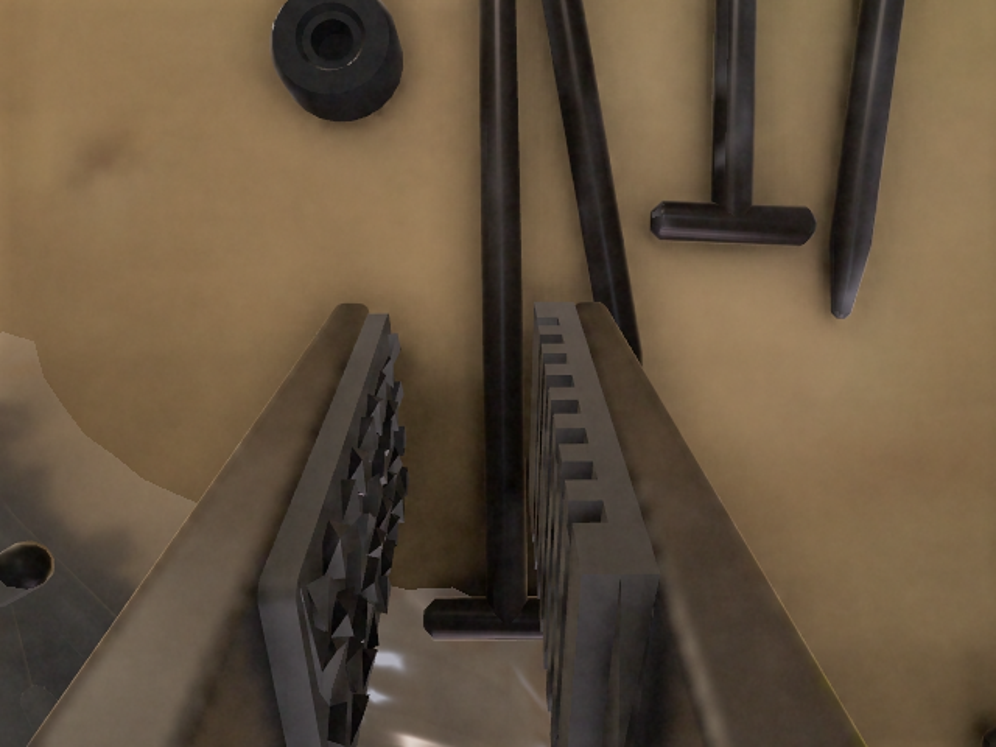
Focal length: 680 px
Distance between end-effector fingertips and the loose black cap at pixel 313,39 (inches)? 1.9
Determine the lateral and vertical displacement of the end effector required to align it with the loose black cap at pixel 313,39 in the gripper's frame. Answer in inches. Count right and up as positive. -0.8, 1.4
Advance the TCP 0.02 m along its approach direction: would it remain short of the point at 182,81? Yes.
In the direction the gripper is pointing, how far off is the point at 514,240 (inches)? 0.6
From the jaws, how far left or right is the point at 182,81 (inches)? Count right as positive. -1.5
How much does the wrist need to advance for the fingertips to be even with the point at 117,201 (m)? 0.024
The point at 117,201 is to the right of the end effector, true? No.
